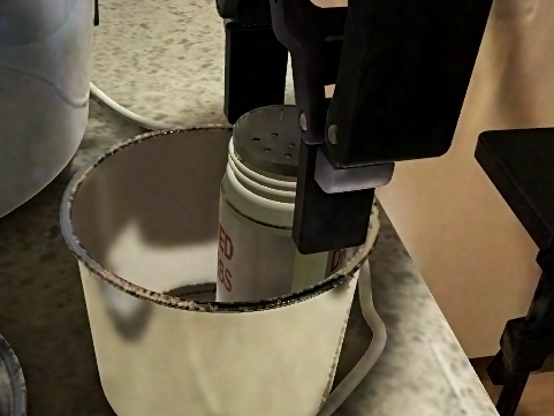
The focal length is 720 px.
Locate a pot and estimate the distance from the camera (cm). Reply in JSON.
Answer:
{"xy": [188, 400], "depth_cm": 23.1}

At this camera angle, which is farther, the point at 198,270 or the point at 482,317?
the point at 482,317

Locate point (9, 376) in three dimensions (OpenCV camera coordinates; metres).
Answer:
(-0.090, 0.057, 0.245)

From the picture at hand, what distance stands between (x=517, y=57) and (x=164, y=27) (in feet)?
1.968

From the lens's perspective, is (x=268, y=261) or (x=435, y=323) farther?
(x=435, y=323)

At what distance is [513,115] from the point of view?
3.445 ft

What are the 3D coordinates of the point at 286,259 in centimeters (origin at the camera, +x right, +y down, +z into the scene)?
(0.3, 1.7, 23.3)

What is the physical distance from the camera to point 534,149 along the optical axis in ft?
1.827

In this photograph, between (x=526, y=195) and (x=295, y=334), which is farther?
(x=526, y=195)

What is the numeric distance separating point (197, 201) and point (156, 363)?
0.298ft

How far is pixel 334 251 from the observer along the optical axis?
240 millimetres

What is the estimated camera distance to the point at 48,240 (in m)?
0.347

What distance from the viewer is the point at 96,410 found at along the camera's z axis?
26.9 centimetres

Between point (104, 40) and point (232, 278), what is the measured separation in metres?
0.343

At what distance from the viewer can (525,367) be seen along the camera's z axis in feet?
1.567

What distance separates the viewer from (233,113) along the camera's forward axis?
26.4cm

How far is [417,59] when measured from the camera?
0.148 meters

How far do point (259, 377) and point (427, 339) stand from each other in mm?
111
